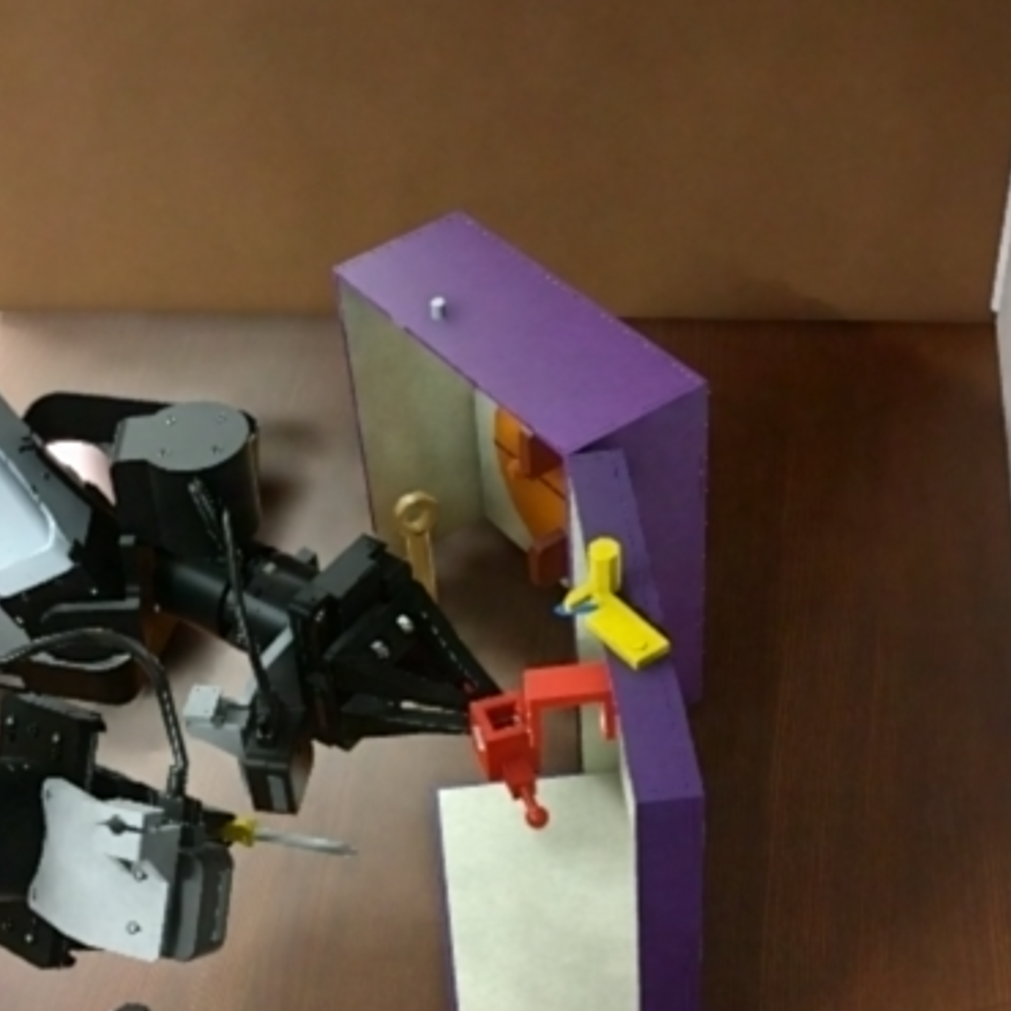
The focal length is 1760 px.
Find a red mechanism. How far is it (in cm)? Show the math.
Position in the image: (506, 719)
Endpoints: (492, 697), (527, 824)
Size in the image = sqrt((527 - 492)^2 + (824 - 697)^2) = 132 px
True size ≈ 6.4 cm
Depth = focal length * true size / size in the image = 1760 * 6.4 / 132 = 85.3 cm
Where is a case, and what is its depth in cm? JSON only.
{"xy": [624, 883], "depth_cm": 97.4}
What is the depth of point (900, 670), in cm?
107.5
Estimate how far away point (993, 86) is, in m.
1.177
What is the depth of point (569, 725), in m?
1.078
